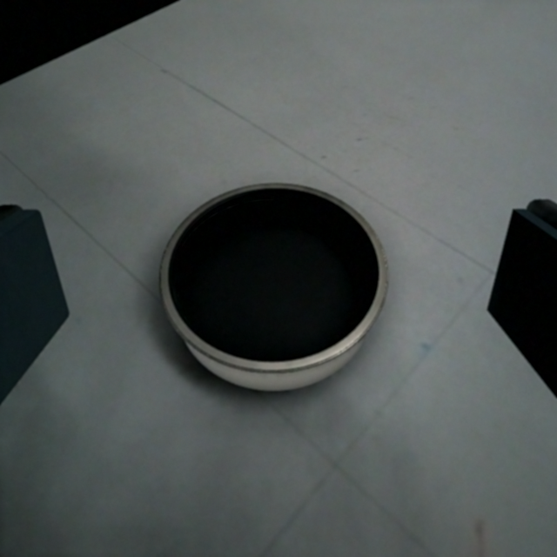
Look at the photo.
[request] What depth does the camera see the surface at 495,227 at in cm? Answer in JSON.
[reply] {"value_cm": 17.3}
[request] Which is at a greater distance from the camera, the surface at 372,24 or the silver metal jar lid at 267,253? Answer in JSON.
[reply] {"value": "surface at 372,24"}
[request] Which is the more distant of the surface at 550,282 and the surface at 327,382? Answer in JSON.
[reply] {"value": "surface at 327,382"}
